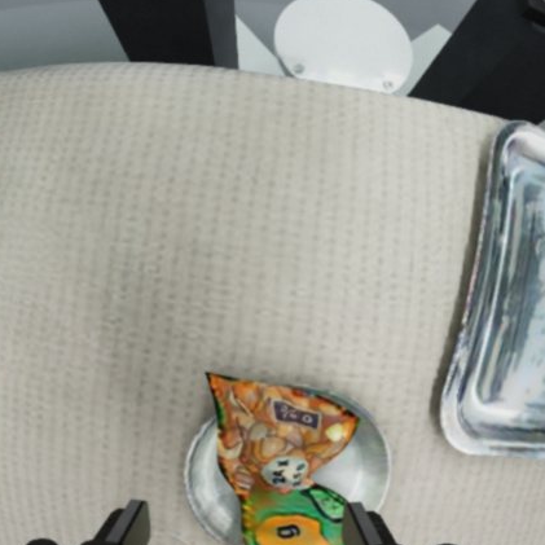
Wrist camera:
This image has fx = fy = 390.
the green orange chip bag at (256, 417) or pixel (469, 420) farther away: pixel (469, 420)
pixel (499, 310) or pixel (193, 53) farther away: pixel (193, 53)
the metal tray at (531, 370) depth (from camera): 27.0 cm
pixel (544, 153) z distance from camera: 27.5 cm
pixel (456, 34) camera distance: 49.3 cm
